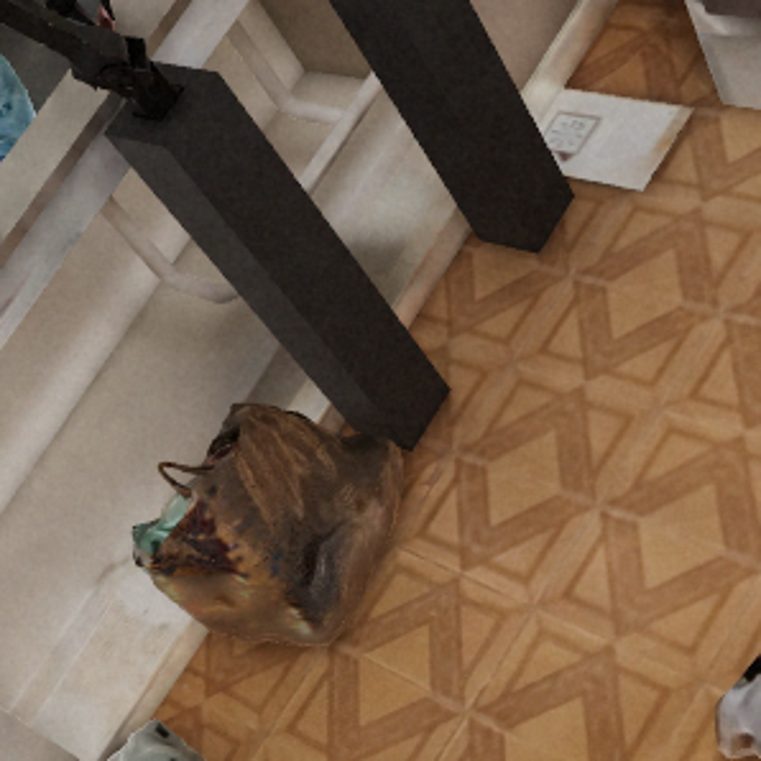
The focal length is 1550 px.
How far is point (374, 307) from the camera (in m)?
2.628
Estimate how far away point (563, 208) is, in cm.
293.3
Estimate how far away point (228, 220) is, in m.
2.334
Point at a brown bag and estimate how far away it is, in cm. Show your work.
Position in the image: (259, 542)
Edges: (219, 635), (308, 416)
Apparent size = √((308 − 219)² + (635 − 416)²) = 236 px
True size ≈ 41.9 cm
Depth = focal length × true size / apparent size = 1550 × 41.9 / 236 = 275.2 cm
